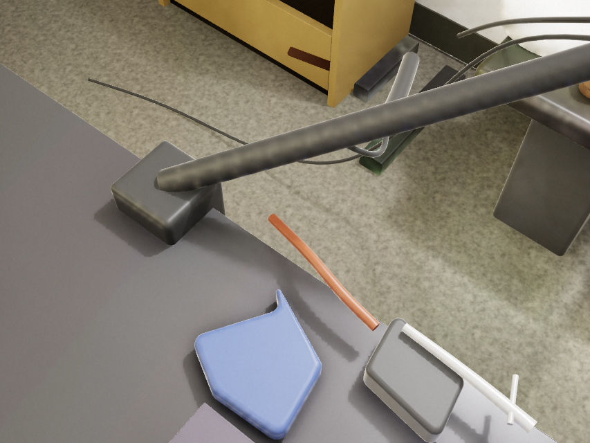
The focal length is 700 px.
How wide does the small blue case at (250, 363) measure? Measure in millimetres.
Answer:
92 millimetres
